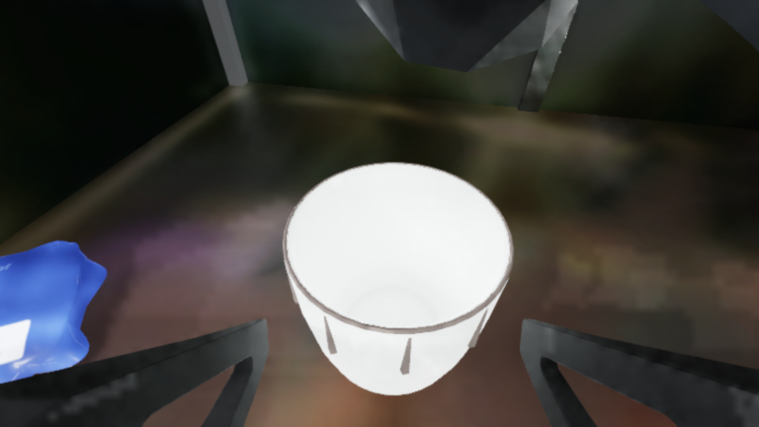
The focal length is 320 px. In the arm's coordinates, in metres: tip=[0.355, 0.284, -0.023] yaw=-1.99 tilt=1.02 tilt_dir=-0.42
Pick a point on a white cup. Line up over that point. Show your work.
White cup: at (415, 244)
Where the gripper would land: (391, 373)
Error right in the image ≈ 0.013 m
Error up in the image ≈ 0.054 m
Image right, in the arm's axes = (cos(yaw), sin(yaw)) = (cos(-1.99), sin(-1.99)) = (-0.407, -0.913)
Image up, in the arm's axes = (-sin(yaw), cos(yaw)) = (0.913, -0.407)
Move = error right × image right + error up × image up = 0.013 × (-0.407, -0.913) + 0.054 × (0.913, -0.407) = (0.044, -0.034) m
Goal = tip + move = (0.355, 0.284) + (0.044, -0.034) = (0.399, 0.250) m
Length of the move = √(0.044² + (-0.034)²) = 0.056 m
Lined up before the move (within 0.02 m)? 0.056 ≥ 0.02, so no
